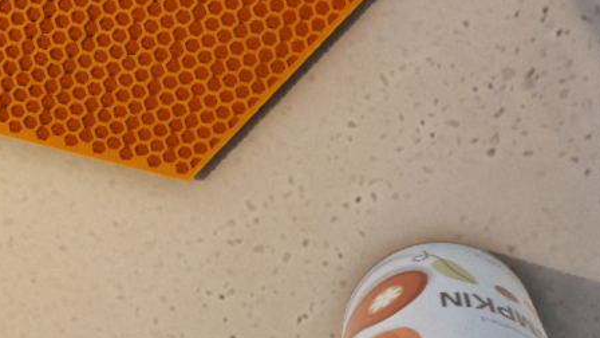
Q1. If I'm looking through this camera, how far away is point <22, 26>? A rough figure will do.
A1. about 30 cm

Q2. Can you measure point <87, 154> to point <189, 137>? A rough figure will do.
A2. about 4 cm

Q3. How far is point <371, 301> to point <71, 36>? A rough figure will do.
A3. about 14 cm

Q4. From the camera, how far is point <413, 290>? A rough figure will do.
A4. about 27 cm

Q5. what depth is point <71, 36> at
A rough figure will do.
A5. about 30 cm

